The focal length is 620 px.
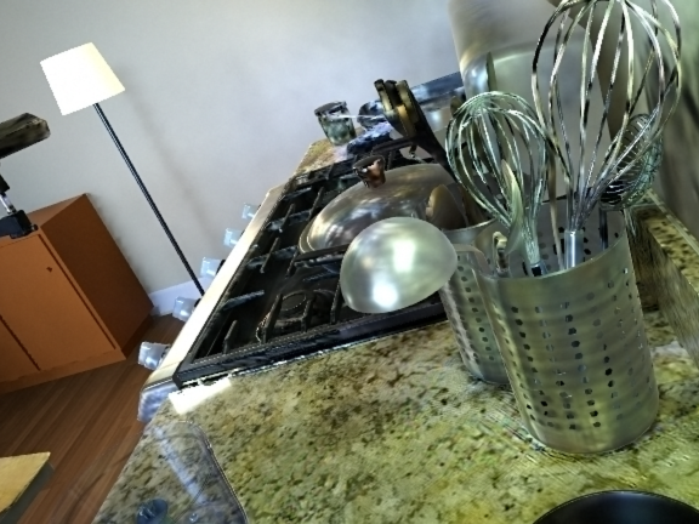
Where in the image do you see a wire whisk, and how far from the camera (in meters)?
(577, 255), 0.447 meters

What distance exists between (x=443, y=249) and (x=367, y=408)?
0.295 m

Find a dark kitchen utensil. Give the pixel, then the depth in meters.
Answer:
(416, 127), 0.635 meters

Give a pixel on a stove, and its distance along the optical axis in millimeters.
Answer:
(276, 346), 809 millimeters

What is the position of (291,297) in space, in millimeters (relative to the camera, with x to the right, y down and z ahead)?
(-90, 56, 976)

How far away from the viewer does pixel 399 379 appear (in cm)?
68.4

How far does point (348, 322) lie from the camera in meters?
0.791

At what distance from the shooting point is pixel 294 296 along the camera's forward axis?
0.976 m

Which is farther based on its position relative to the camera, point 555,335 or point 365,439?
point 365,439

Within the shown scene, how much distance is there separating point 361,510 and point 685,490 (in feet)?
0.864

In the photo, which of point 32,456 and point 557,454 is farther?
point 32,456

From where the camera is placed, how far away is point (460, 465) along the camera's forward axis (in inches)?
21.28

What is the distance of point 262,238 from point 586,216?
84.5 centimetres

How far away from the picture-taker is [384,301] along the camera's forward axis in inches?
16.26

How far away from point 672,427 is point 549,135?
0.266 m

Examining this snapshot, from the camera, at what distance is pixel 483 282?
0.457 metres

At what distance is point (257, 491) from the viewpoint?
61.5 cm

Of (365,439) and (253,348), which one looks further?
(253,348)

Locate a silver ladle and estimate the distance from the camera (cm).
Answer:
(403,260), 41.0 cm

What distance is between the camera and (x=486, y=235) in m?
0.514

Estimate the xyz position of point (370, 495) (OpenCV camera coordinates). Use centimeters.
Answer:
(1.9, 20.9, 55.2)
